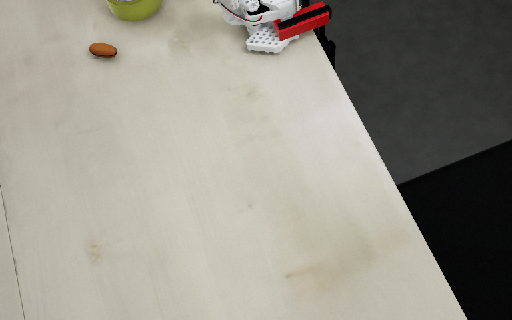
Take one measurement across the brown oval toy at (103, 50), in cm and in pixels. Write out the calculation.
True size ≈ 4.9 cm
Edges: (89, 50), (117, 50)
Size in the image = 117 - 89 = 28 px
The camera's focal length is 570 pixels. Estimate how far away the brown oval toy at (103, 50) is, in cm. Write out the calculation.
Distance = focal length · true size / size in the image = 570 · 4.9 / 28 = 99.8 cm
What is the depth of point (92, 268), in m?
0.830
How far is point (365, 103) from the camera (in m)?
1.736
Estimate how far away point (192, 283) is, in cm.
80.4
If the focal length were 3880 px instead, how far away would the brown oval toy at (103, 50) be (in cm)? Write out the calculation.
Distance = focal length · true size / size in the image = 3880 · 4.9 / 28 = 679.0 cm
